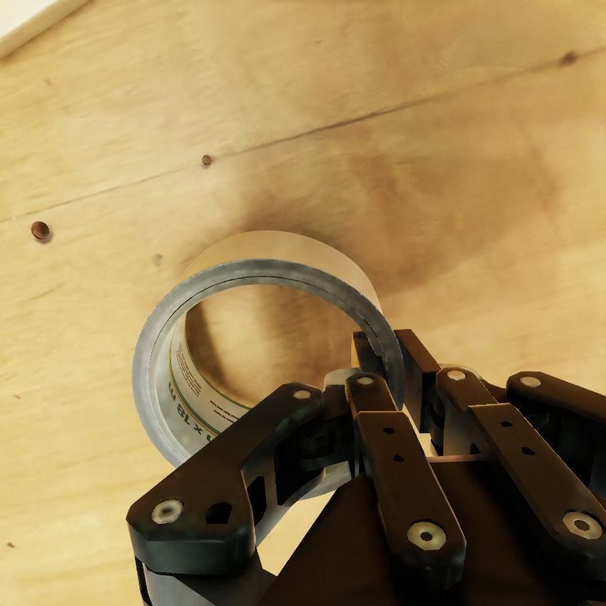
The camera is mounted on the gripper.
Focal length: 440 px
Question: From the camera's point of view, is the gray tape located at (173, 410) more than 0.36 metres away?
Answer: No.

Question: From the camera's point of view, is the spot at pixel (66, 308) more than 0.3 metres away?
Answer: No.

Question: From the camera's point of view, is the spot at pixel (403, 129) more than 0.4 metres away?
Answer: No.

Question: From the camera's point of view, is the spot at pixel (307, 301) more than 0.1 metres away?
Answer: Yes.

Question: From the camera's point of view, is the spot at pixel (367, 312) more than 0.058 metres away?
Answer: Yes.

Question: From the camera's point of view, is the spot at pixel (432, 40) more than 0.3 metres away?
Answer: No.

